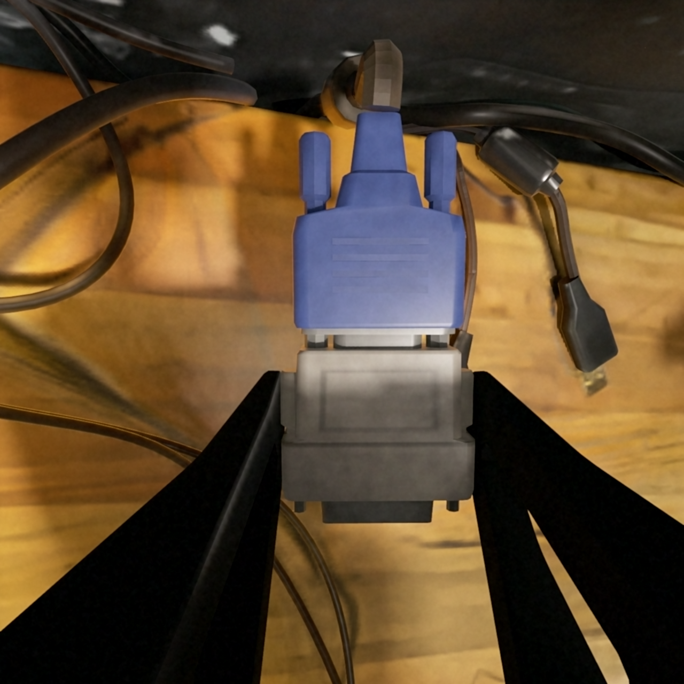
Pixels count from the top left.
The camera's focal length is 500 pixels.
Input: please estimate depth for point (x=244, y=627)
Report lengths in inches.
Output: 3.3 in
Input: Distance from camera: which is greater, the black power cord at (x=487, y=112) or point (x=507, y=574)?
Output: the black power cord at (x=487, y=112)
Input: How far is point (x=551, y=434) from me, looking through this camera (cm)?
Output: 7.7 cm
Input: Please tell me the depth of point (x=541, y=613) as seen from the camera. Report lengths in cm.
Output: 8.4 cm
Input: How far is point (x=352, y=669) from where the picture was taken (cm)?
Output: 17.5 cm
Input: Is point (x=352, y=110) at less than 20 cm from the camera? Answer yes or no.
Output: yes
